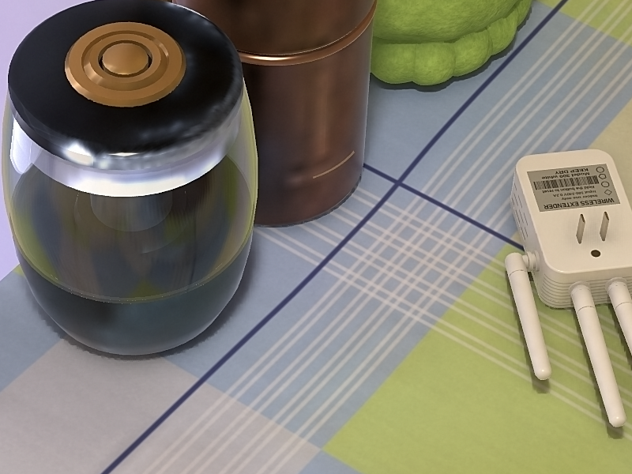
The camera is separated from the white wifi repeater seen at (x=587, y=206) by one thousand one hundred three millimetres.
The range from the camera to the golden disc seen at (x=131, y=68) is nine hundred sixty-three millimetres.
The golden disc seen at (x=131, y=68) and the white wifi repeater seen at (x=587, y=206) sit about two hundred eighty millimetres from each other.
